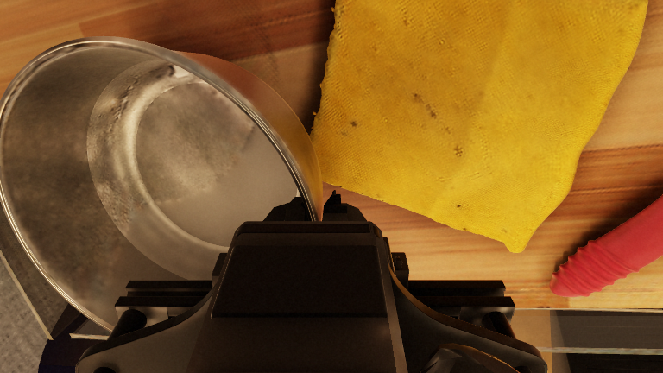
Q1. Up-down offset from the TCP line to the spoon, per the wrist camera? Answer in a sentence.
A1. I'd say 1.1 centimeters down.

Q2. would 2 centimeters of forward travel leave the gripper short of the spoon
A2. no

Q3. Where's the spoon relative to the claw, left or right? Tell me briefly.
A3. Easy: right.

